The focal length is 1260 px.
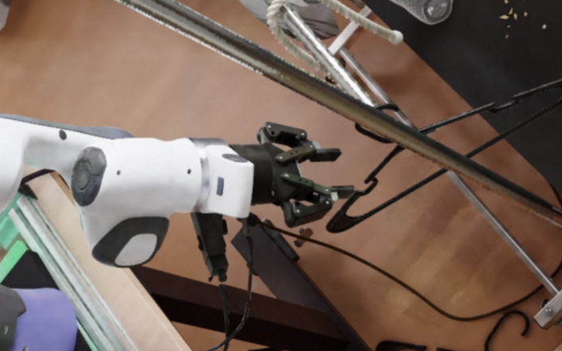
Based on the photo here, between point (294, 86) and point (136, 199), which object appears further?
point (136, 199)

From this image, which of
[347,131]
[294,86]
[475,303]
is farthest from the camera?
[347,131]

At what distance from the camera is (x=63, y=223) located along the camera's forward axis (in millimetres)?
1924

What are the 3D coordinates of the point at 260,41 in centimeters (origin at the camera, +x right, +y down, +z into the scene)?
(-4.4, -29.3, 274.8)

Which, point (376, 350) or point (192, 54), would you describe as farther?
point (192, 54)

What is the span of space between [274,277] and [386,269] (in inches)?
8.46

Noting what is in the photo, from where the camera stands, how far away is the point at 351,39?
245.7 centimetres

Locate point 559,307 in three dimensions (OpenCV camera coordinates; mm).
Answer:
(455, 215, 2067)

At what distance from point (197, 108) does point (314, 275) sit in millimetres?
520

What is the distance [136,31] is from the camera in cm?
298.2

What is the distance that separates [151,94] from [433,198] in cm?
80.5

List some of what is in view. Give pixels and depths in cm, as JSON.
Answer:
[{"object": "clothes rack", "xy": [354, 110], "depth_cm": 138.9}, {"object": "hanger", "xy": [385, 349], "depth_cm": 238.1}, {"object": "white rope", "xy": [356, 17], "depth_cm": 165.9}]

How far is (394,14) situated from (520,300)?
1.939 ft

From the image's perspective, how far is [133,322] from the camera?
179.0 centimetres

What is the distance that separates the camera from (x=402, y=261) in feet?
7.909

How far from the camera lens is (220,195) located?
144.1 cm

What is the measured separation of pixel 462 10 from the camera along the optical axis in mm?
1922

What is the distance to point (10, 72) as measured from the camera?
3217 mm
